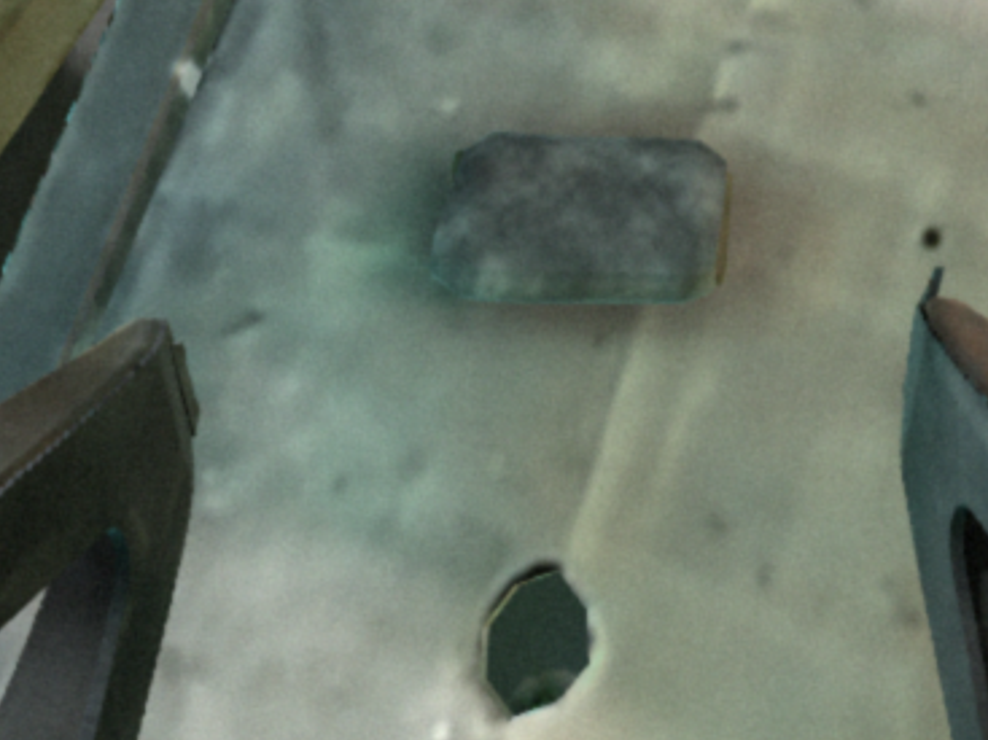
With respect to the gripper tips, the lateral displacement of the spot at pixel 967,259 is 5 centimeters to the right.
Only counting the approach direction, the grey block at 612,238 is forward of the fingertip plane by 5 centimeters.
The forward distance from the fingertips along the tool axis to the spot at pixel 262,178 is 7 centimeters.
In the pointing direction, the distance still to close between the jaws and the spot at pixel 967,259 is 6 centimeters.
